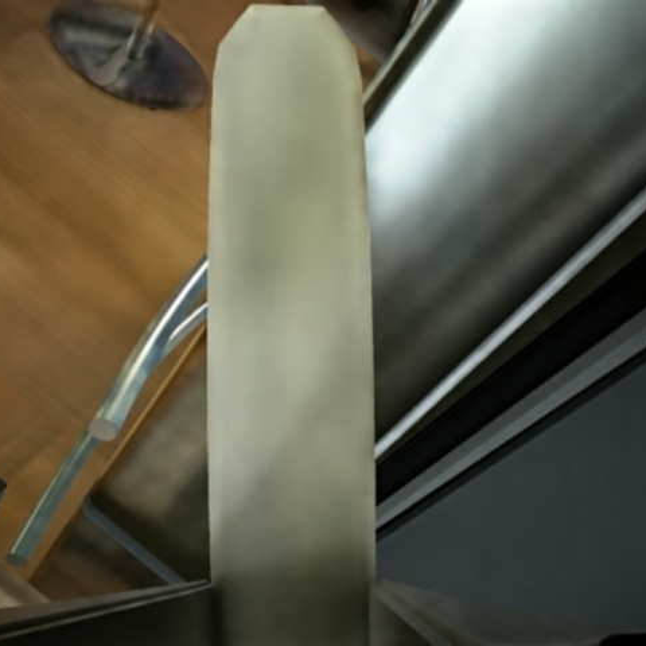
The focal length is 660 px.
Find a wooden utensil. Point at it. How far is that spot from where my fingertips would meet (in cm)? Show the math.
Where the fingertips would meet: pixel (288, 612), depth ≈ 8.7 cm
Wooden utensil: pixel (265, 378), depth ≈ 7.6 cm
Forward = object depth - fingertip depth = 7.6 - 8.7 = -1.1 cm
Right of the fingertips ≈ -0.2 cm
Down from the fingertips ≈ -3.1 cm
Straight-line distance = √(forward² + right² + down²) = √((-1.1)² + (-0.2)² + (-3.1)²) = 3.3 cm
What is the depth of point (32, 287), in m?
1.453
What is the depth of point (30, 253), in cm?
150.2
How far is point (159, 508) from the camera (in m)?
0.349
